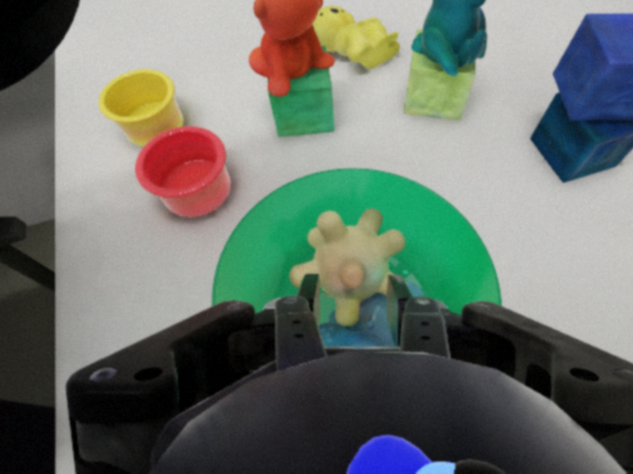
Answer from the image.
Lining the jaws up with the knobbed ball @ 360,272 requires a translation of 6mm right and 1mm up.
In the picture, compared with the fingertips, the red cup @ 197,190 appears higher.
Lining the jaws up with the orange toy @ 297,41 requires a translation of 39mm left and 151mm up.
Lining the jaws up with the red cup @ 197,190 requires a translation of 111mm left and 40mm up.
